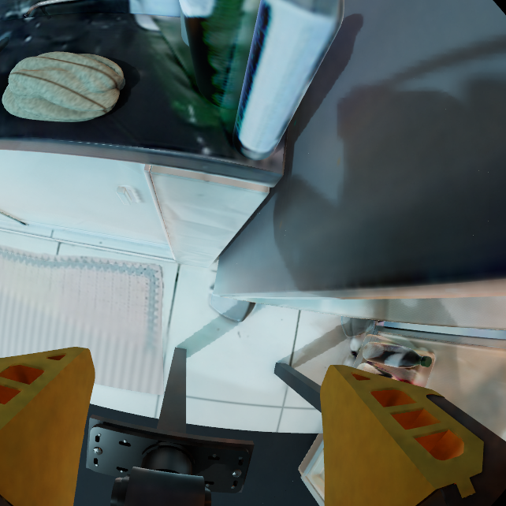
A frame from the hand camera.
What horizontal-and-vertical displacement aligns the gripper with the slim bottle near (x=307, y=1) (mm)?
Answer: Right: 37 millimetres and up: 127 millimetres.
Up-down offset from the TCP line to the spot at (x=146, y=505), per the wrist camera (mm)?
Answer: Down: 192 millimetres.
In gripper coordinates, how is the spot at (x=149, y=459) offset from the fingertips (mm)?
Answer: Left: 74 millimetres, down: 257 millimetres and forward: 89 millimetres.
vertical gripper-frame offset to the spot at (x=128, y=436) (mm)?
Answer: Down: 259 millimetres.
Is the spot at (x=146, y=505) positioned to the left or right of the gripper in this frame?
Answer: Left.
